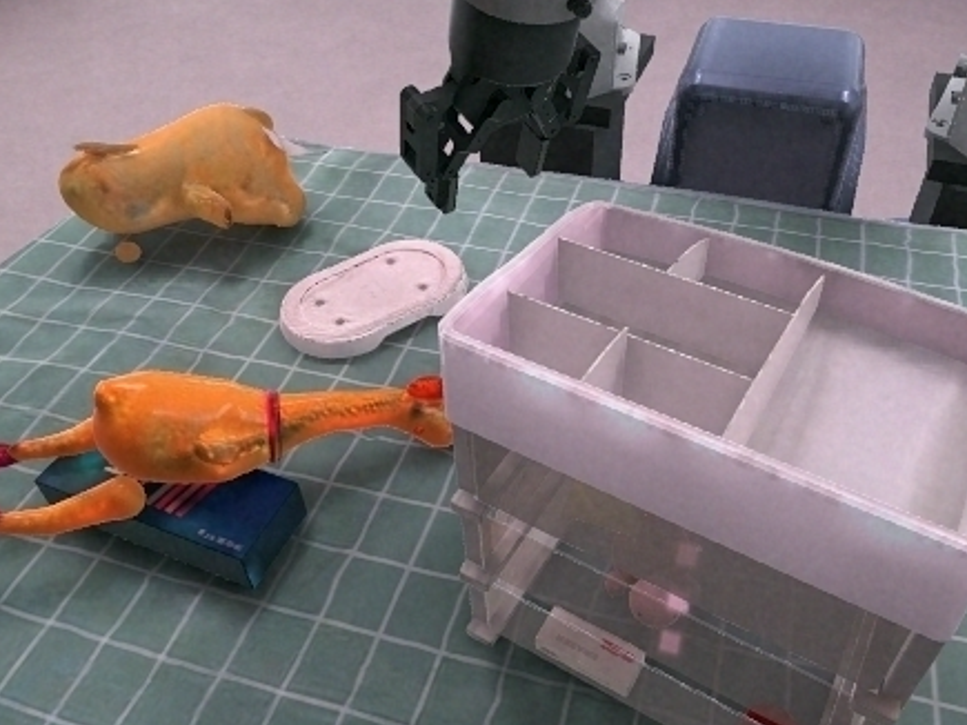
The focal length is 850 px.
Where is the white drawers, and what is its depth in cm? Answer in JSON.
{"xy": [645, 443], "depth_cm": 31.1}
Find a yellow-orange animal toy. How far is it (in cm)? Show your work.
Pixel: (114, 183)
Endpoints: (60, 174), (288, 164)
Apparent size = √((288 - 60)² + (174 - 164)²) = 228 px
Physical size ≈ 18.9 cm
Depth = focal length · physical size / apparent size = 850 · 18.9 / 228 = 70.5 cm
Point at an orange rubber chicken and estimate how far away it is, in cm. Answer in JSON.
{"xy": [127, 414], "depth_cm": 50.6}
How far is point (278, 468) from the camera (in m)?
0.597
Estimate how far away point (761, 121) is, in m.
0.968
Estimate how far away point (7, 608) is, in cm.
51.9
